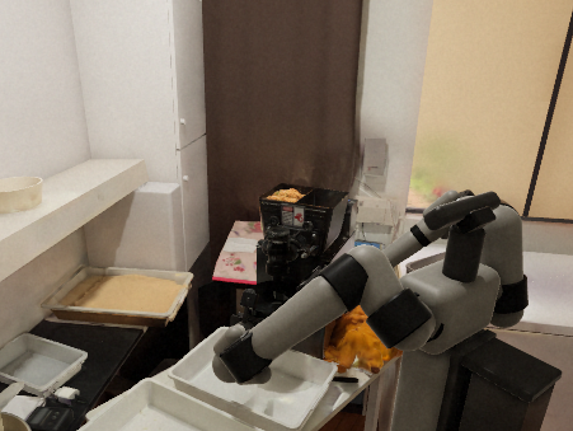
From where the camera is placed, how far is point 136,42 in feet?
6.16

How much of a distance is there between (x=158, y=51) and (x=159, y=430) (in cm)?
141.1

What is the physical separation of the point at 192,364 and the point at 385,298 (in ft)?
2.97

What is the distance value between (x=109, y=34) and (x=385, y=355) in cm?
161.8

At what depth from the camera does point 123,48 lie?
1889 mm

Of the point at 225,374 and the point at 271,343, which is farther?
the point at 225,374

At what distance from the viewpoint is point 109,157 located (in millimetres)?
2048

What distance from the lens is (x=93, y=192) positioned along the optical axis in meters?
1.59

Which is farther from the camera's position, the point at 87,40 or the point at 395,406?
the point at 87,40

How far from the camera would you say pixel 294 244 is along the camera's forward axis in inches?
55.47

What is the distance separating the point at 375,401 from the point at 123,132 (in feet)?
4.96

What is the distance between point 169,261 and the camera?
2018 mm

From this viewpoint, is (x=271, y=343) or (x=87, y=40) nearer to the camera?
(x=271, y=343)

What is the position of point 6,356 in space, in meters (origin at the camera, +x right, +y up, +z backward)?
(-0.937, -0.472, -1.487)

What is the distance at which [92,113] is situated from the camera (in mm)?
1992

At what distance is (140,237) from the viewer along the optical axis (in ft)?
6.54

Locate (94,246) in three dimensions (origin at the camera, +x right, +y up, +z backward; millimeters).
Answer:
(-859, -137, -2035)
